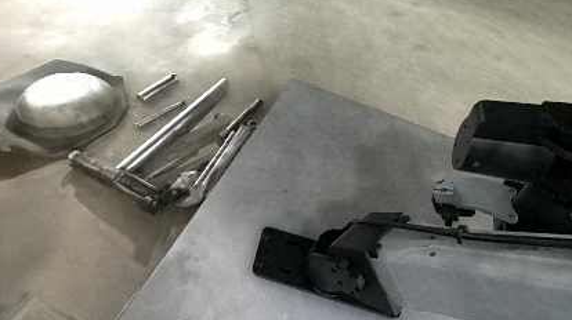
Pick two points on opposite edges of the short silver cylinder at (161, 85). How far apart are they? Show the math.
True size ≈ 11.1 cm
Opposite edges: (138, 100), (176, 77)
Size in pixels = sqrt((176 - 138)^2 + (100 - 77)^2) = 44 px
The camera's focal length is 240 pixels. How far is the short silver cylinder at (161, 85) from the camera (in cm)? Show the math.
Distance = focal length * true size / size in pixels = 240 * 11.1 / 44 = 60.5 cm
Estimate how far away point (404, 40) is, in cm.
102.2
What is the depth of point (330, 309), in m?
0.322
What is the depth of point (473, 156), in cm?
23.1
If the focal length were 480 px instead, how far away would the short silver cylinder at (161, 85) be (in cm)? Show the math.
Distance = focal length * true size / size in pixels = 480 * 11.1 / 44 = 121.1 cm
